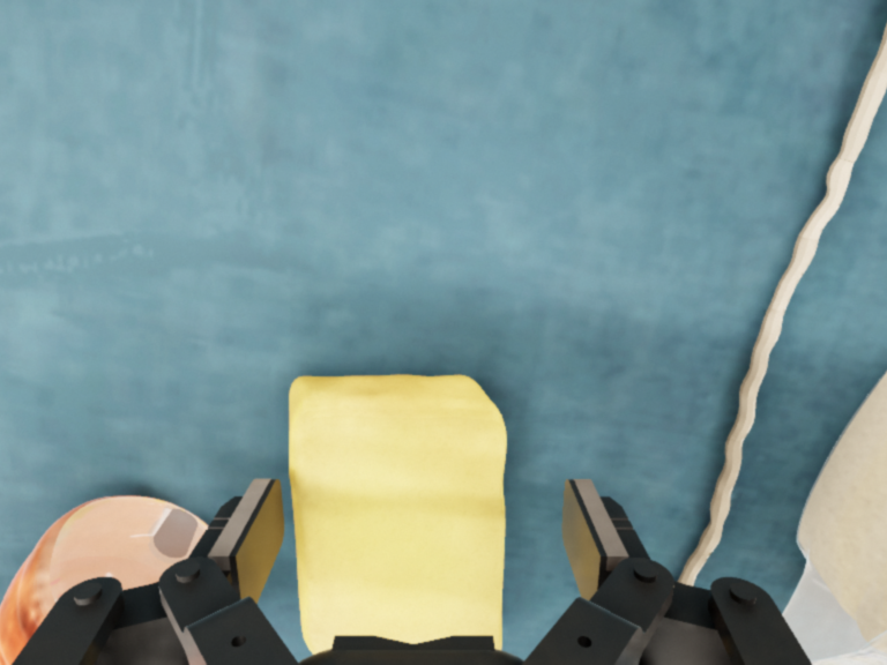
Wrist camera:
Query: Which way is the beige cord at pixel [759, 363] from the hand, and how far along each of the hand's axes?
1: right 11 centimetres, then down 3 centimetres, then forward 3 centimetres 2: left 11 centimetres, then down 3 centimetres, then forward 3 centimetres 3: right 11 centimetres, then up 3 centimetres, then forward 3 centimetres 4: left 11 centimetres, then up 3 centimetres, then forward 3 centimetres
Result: 3
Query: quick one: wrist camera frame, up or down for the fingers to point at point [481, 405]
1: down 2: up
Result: 2
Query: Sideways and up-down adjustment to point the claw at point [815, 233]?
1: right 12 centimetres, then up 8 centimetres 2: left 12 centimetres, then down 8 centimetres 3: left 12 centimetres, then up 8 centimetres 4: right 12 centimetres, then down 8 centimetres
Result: 1
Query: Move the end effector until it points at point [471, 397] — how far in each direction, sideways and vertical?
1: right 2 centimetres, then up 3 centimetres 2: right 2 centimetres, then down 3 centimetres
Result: 1
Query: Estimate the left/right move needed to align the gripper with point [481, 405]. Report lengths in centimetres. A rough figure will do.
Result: Right 2 centimetres.
